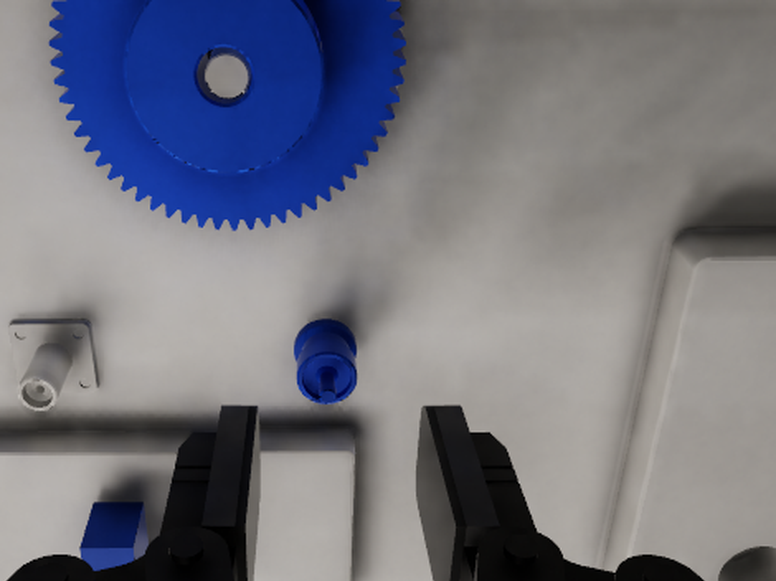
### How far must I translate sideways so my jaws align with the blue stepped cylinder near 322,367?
Left: 0.1 in.

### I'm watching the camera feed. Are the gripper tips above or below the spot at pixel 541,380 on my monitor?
Below.

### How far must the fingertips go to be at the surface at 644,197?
3.3 in.

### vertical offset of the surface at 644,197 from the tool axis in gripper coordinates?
Up: 1.4 in.

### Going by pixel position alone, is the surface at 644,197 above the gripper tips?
Yes.

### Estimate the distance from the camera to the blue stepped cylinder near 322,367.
7.6 in.

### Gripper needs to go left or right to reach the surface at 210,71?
Left.

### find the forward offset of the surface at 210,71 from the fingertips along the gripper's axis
0.9 in.

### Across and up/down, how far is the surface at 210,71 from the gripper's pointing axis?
Left: 0.9 in / up: 2.6 in.

